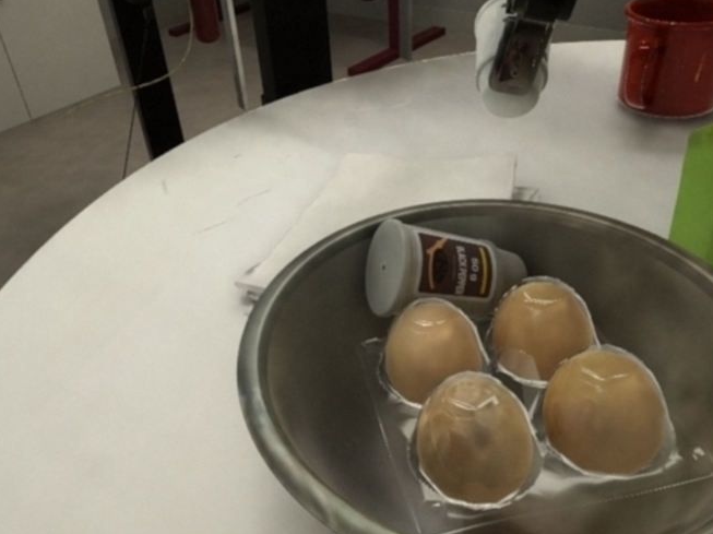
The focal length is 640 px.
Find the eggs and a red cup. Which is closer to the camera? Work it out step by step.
Eggs: at (486, 387), depth ≈ 22.3 cm
Red cup: at (678, 36), depth ≈ 49.8 cm
Depths: 22.3 < 49.8
Closer to the camera: eggs
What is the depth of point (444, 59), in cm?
70.9
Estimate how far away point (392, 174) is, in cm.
46.6
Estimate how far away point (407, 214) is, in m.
0.319
